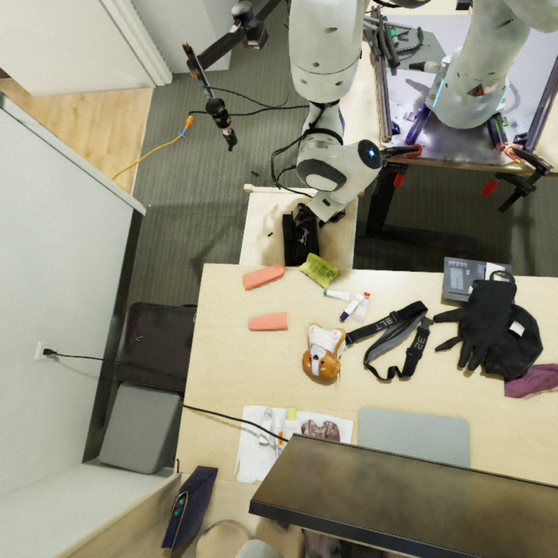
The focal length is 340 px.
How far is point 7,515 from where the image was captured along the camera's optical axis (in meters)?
1.078

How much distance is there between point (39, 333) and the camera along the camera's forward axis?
4.402 feet

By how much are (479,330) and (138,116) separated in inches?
88.67

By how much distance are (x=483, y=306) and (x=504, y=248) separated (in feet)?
3.283

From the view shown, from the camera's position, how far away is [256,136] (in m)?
1.997

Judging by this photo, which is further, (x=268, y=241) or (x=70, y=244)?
(x=70, y=244)

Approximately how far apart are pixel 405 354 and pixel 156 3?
6.836 ft

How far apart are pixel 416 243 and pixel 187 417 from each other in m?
1.245

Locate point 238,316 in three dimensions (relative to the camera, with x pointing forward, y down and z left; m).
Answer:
(0.958, 0.104, 0.112)

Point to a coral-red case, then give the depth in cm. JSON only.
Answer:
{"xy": [266, 272], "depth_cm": 95.6}

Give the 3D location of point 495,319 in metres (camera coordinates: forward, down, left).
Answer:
(0.794, 0.093, -0.500)

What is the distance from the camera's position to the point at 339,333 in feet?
2.753

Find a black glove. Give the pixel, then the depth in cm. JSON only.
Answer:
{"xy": [482, 318], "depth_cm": 81.5}

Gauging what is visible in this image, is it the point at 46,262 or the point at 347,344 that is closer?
the point at 347,344

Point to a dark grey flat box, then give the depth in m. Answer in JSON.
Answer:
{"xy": [463, 269], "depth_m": 0.886}

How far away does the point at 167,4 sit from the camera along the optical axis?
70.01 inches

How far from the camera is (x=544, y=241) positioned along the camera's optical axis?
159.1cm

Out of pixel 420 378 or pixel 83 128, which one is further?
pixel 83 128

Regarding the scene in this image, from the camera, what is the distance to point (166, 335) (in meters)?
1.560

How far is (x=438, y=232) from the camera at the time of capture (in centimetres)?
160.1

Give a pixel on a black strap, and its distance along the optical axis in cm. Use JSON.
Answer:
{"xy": [402, 320], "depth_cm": 87.7}
